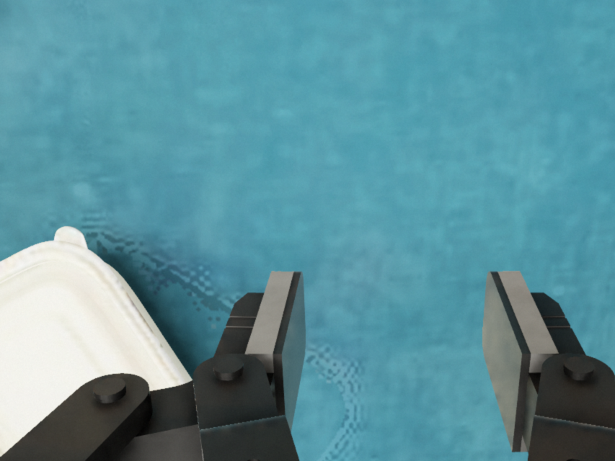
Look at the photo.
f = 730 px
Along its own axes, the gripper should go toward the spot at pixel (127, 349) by 14 centimetres to the left and 13 centimetres down.
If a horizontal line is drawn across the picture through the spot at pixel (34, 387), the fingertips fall above it.
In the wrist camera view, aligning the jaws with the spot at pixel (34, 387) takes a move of 19 centimetres to the left and 16 centimetres down.
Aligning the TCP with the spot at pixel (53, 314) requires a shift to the left.
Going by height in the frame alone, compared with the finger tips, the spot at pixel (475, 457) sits lower.
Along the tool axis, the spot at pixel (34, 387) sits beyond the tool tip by 20 centimetres.
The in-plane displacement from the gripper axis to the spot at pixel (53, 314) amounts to 18 centimetres to the left and 11 centimetres down.
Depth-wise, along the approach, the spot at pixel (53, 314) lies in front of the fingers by 20 centimetres.
